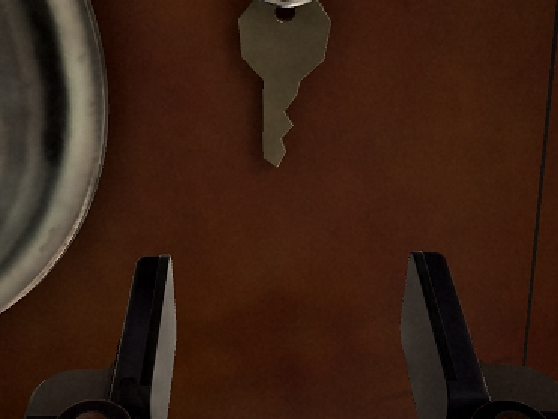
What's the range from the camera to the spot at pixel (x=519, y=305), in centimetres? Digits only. 25
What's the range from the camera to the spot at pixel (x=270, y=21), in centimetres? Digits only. 19
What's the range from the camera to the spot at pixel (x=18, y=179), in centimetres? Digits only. 21
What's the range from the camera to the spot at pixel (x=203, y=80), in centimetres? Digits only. 20
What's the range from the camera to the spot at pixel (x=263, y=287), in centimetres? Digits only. 24
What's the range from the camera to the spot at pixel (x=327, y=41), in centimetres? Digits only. 19
